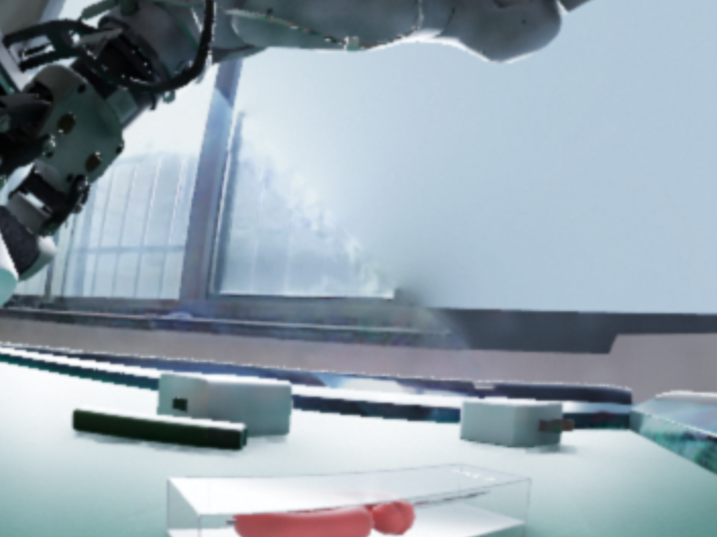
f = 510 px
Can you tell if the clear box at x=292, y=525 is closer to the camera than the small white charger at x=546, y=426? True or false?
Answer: True
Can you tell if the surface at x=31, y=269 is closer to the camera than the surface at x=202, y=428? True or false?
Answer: False
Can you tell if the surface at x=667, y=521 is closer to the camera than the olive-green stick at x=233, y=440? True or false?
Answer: True
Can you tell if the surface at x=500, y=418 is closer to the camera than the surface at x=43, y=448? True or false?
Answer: False
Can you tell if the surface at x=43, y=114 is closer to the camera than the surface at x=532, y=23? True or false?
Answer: True
